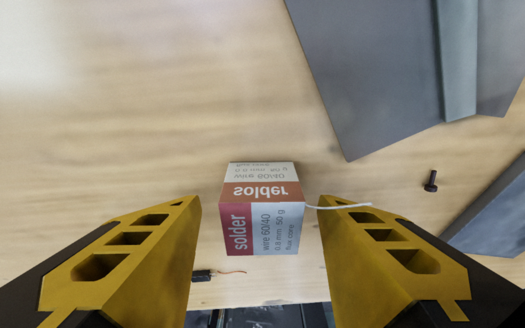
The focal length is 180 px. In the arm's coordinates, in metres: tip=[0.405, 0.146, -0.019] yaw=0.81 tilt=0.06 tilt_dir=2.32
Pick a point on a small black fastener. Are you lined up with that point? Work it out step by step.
Small black fastener: pixel (427, 187)
Going straight down, the gripper lands at: (259, 186)
Offset right in the image ≈ 0.100 m
Offset up in the image ≈ 0.002 m
Image right, in the arm's axes = (cos(yaw), sin(yaw)) = (cos(0.81), sin(0.81)) = (0.689, 0.724)
Image up, in the arm's axes = (-sin(yaw), cos(yaw)) = (-0.724, 0.689)
Move = offset right · image right + offset up · image up = 0.100 · (0.689, 0.724) + 0.002 · (-0.724, 0.689) = (0.067, 0.074) m
Goal = tip + move = (0.405, 0.146) + (0.067, 0.074) = (0.472, 0.220) m
Distance to move = √(0.067² + 0.074²) = 0.100 m
Lined up (within 0.02 m)? 0.100 ≥ 0.02, so no
